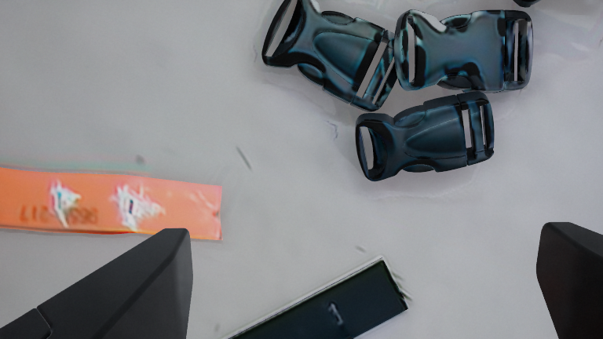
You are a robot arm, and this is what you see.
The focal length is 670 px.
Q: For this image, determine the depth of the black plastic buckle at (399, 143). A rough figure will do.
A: About 22 centimetres.
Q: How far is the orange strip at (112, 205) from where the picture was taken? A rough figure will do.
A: About 23 centimetres.
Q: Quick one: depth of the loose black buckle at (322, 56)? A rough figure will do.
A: About 23 centimetres.
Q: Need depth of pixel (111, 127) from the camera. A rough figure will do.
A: About 24 centimetres.
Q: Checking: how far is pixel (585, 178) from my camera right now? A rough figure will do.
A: About 24 centimetres.
